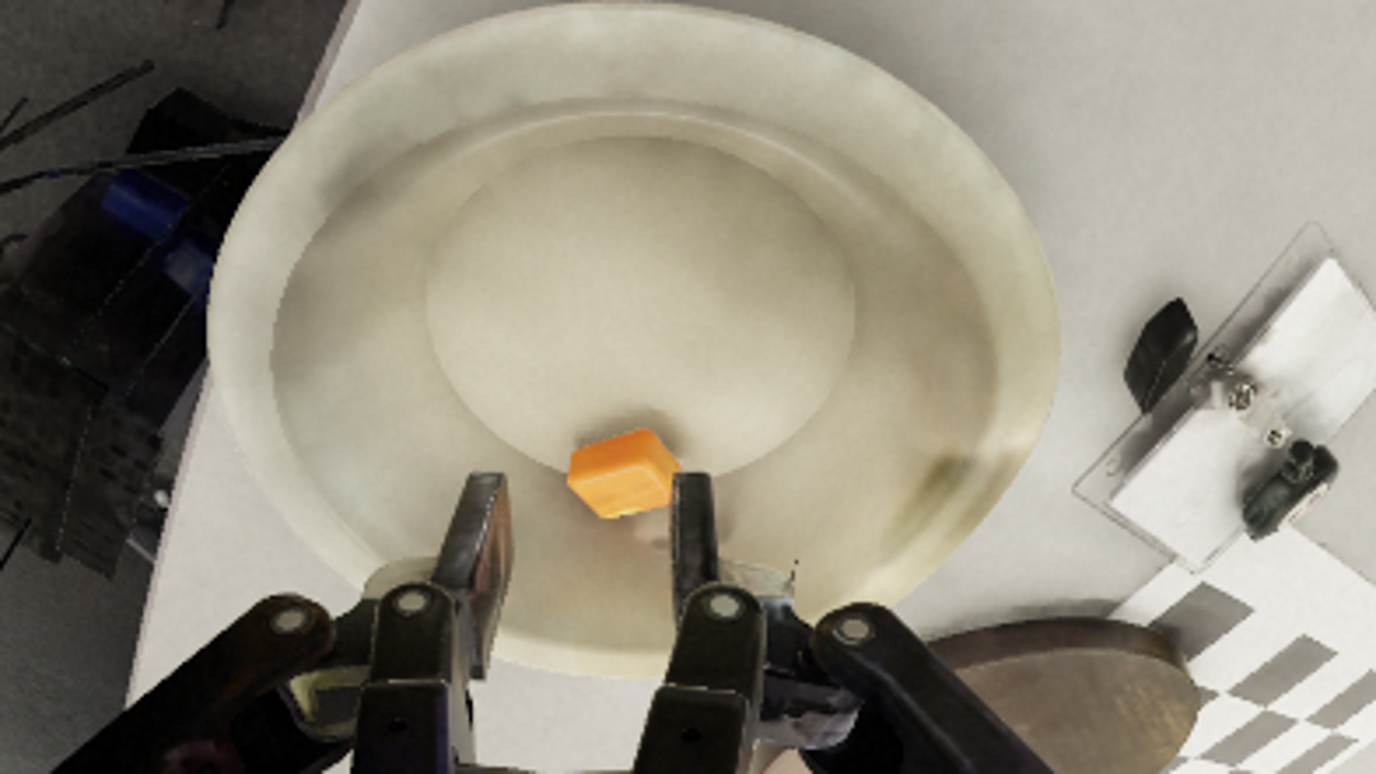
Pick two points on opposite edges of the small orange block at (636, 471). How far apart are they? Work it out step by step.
Real size: about 2.3 cm
Opposite edges: (577, 491), (674, 459)
Size in pixels = sqrt((674 - 577)^2 + (491 - 459)^2) = 102 px
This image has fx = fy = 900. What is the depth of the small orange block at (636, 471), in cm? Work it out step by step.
Depth = focal length * real size / size in pixels = 900 * 2.3 / 102 = 20.3 cm
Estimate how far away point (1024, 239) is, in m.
0.133
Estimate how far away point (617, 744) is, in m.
0.291
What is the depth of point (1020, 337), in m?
0.143
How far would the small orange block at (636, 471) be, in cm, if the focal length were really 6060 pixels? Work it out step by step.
Depth = focal length * real size / size in pixels = 6060 * 2.3 / 102 = 136.6 cm
